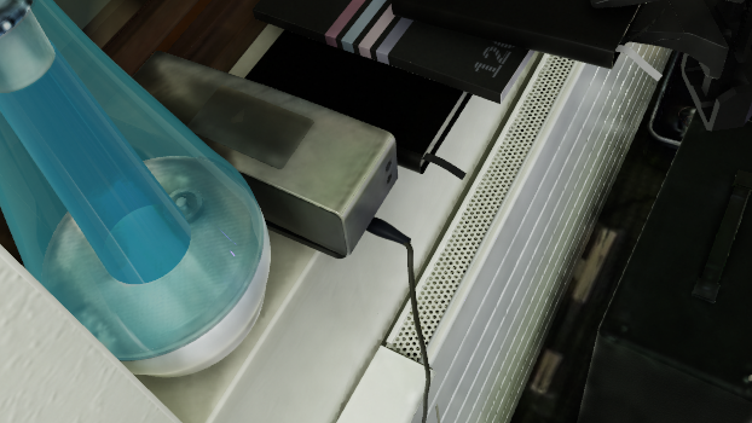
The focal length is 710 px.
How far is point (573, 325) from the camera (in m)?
1.449
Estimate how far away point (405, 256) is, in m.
0.563
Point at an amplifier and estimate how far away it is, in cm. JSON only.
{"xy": [671, 390], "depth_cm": 100.5}
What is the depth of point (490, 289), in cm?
65.1
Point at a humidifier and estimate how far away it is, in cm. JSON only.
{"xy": [79, 192], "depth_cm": 27.4}
